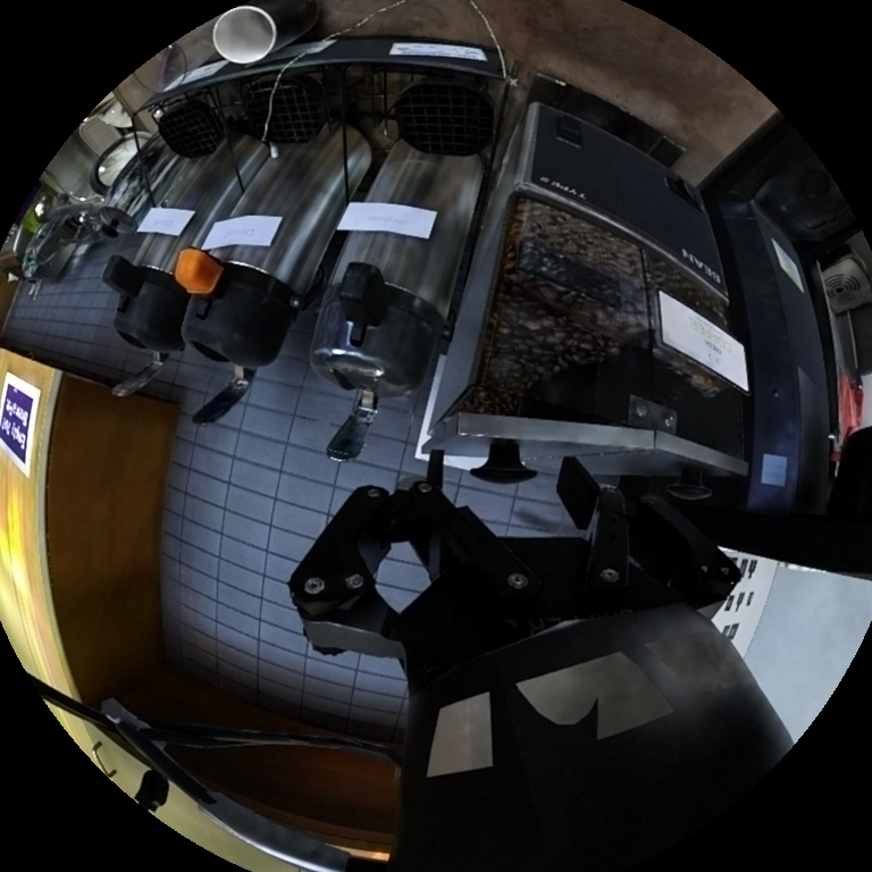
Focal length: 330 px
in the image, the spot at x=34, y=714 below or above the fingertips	below
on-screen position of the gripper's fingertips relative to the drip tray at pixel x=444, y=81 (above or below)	below
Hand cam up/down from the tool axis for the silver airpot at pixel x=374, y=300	up
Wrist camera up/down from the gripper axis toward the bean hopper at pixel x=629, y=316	up
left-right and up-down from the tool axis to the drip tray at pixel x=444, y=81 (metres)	0.03 left and 0.33 up
